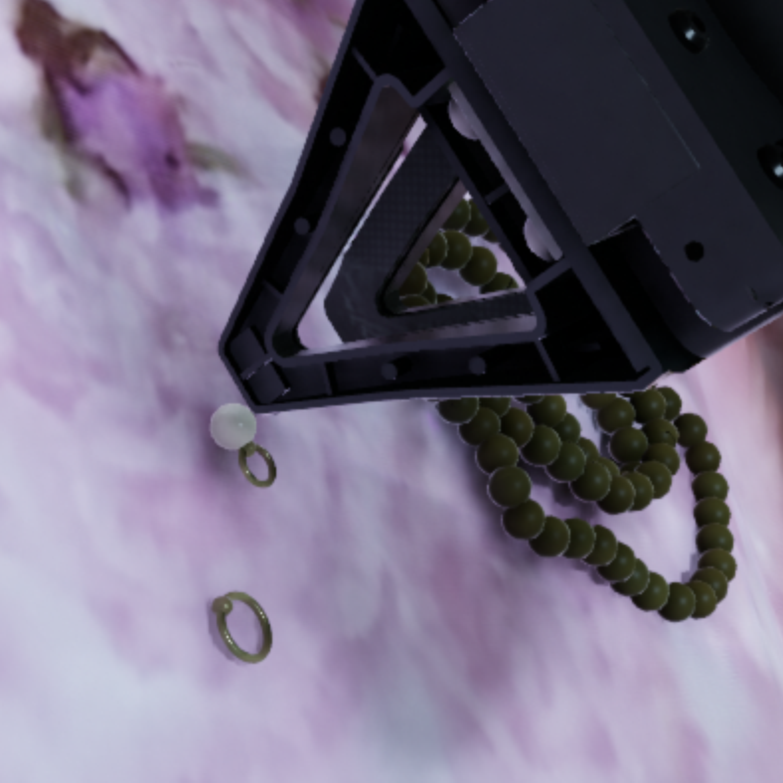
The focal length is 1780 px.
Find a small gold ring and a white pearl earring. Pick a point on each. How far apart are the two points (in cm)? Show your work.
Small gold ring: at (221, 609), depth ~ 29.1 cm
White pearl earring: at (227, 424), depth ~ 30.8 cm
Offset in the image plane ~ 2.9 cm
Depth offset = 30.8 - 29.1 = 1.7 cm
Distance = sqrt(offset in the image plane**2 + depth offset**2) = sqrt(2.9**2 + 1.7**2) = 3.4 cm
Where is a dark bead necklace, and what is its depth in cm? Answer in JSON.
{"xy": [495, 450], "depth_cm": 35.9}
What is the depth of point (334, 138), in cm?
25.6
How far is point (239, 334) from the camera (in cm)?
28.5
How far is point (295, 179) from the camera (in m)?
0.27
